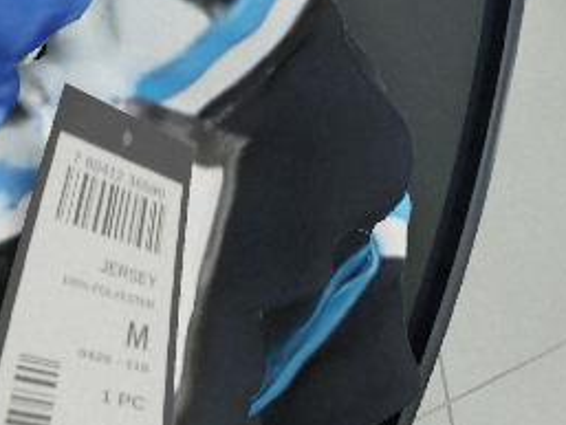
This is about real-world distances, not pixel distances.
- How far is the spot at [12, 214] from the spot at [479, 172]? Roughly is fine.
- 15 cm
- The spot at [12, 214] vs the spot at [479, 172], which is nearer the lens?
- the spot at [12, 214]
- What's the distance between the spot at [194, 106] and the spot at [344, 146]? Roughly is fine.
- 4 cm
